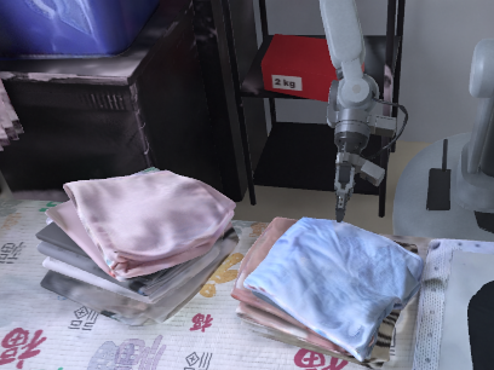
the light blue folded garment at column 338, row 267 est. width: 264 mm
